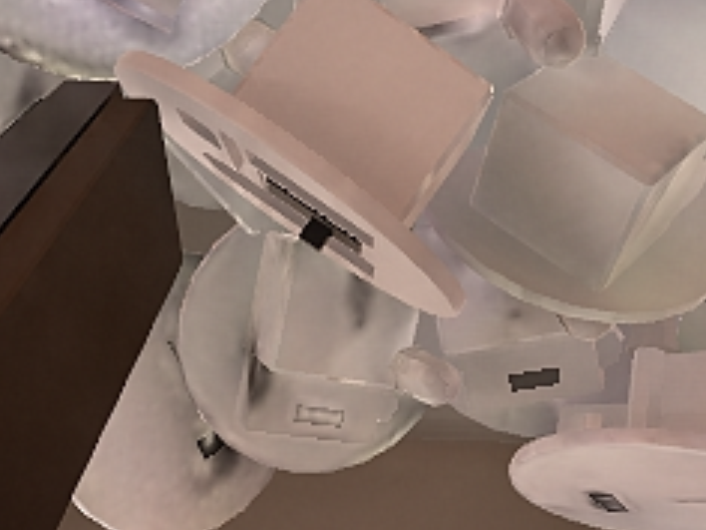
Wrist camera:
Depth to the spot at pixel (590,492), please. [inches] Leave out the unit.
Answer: 4.1
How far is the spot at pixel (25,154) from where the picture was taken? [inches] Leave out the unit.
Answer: 2.6
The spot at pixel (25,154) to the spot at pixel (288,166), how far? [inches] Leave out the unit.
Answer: 0.6
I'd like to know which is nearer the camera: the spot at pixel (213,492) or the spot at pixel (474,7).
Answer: spot at pixel (474,7)
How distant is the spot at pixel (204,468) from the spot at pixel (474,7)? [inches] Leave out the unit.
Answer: 2.5
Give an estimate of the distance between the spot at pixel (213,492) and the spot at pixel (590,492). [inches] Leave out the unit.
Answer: 1.8
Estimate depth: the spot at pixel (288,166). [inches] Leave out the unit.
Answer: 2.7
